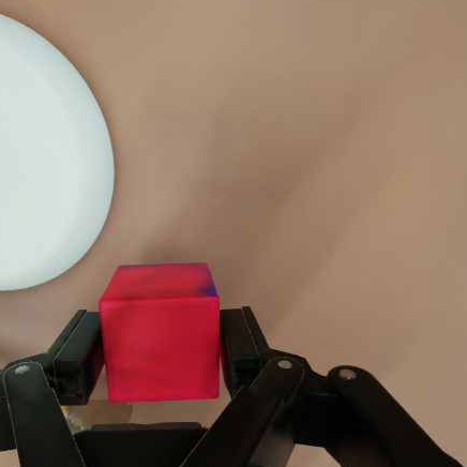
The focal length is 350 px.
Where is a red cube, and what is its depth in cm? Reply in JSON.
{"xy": [140, 355], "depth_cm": 14.8}
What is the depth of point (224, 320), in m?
0.157
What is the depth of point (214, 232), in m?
0.255
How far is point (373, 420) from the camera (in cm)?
9.0
